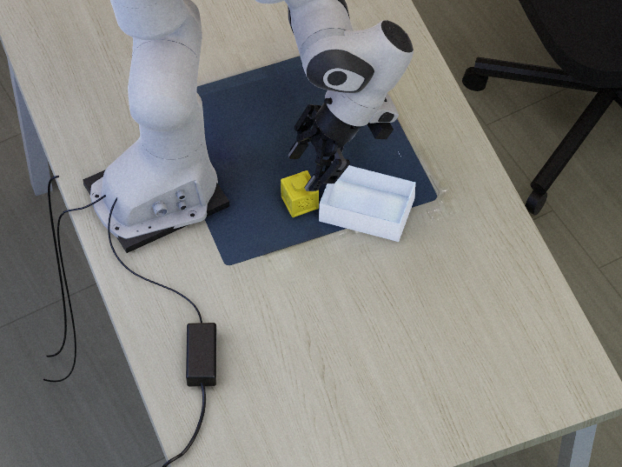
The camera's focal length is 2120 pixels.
ok so the white box seen at (352, 199) and the spot at pixel (51, 443), which one is further away from the camera in this shot

the spot at pixel (51, 443)

Tell me how far into the scene the yellow block seen at (299, 203) sits, measured from the camera.

12.1 feet

Check whether the spot at pixel (103, 406) lies at a greater depth than the power adapter seen at (206, 342).

yes

Along the camera's viewing axis, how much farther is the spot at pixel (490, 2) than the spot at pixel (93, 76)?

3.6 feet

